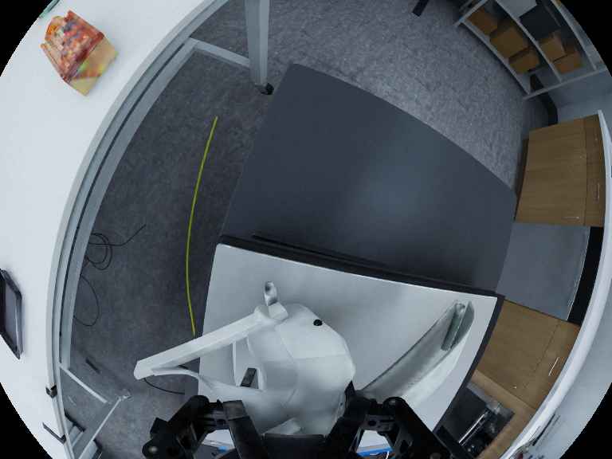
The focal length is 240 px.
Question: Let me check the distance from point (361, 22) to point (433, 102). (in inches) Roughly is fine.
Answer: roughly 28 in

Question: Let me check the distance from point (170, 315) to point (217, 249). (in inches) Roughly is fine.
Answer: roughly 44 in

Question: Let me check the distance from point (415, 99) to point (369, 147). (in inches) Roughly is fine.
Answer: roughly 47 in

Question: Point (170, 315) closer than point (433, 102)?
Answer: yep

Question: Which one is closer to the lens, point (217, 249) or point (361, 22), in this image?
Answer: Looks like point (217, 249).

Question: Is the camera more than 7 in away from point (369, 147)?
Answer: yep

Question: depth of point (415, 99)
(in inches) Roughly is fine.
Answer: Roughly 46 in.

